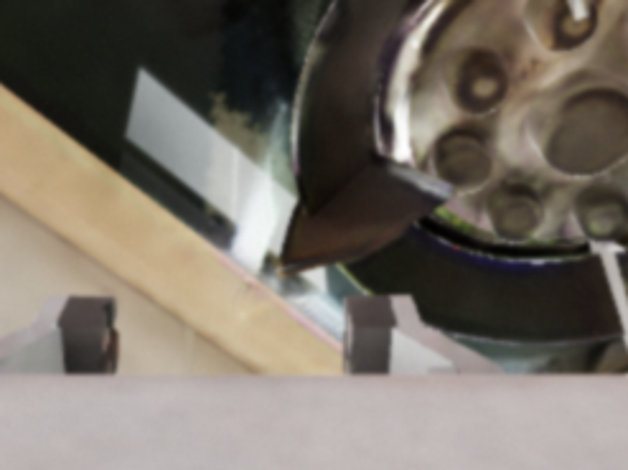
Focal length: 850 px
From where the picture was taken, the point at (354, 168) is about 36.3 cm away.
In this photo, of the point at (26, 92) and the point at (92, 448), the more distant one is the point at (26, 92).
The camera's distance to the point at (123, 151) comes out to 38.6 cm.
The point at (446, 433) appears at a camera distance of 12.5 cm.
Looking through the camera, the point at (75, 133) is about 37.9 cm away.
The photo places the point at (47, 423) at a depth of 12.4 cm.
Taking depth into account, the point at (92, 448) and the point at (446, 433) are 5.1 cm apart.
